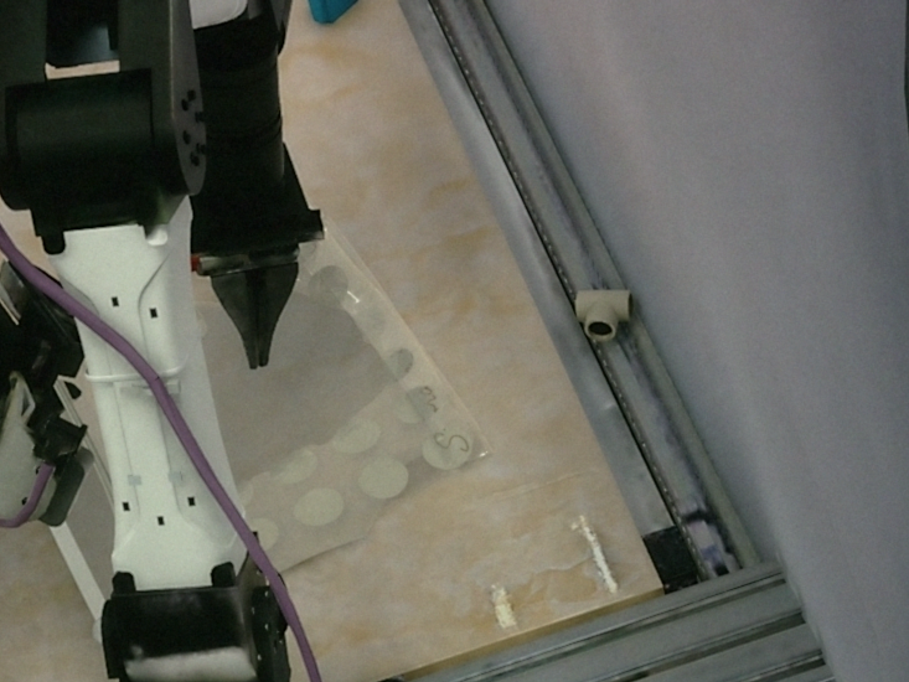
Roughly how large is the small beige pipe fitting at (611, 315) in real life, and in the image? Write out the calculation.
Physical size: about 3.5 cm
Edges: (576, 315), (633, 315)
Size in the image = 633 - 576 = 57 px
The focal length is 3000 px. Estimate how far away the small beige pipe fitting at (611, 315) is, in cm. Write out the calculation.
Depth = focal length * physical size / size in the image = 3000 * 3.5 / 57 = 184.2 cm
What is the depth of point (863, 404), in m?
1.246
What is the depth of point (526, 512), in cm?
170.2
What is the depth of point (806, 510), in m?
1.482
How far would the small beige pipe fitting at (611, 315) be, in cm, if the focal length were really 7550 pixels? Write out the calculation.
Depth = focal length * physical size / size in the image = 7550 * 3.5 / 57 = 463.6 cm
